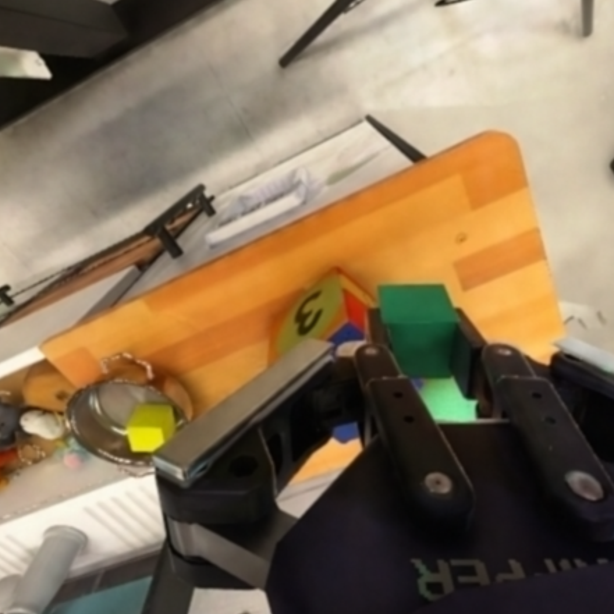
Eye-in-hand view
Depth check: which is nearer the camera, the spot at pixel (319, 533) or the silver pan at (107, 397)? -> the spot at pixel (319, 533)
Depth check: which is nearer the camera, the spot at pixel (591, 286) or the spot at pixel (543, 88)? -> the spot at pixel (543, 88)
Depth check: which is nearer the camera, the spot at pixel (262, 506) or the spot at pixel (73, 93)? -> the spot at pixel (262, 506)
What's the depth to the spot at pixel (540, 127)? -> 74.5 centimeters
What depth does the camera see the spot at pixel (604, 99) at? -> 71.2 centimeters
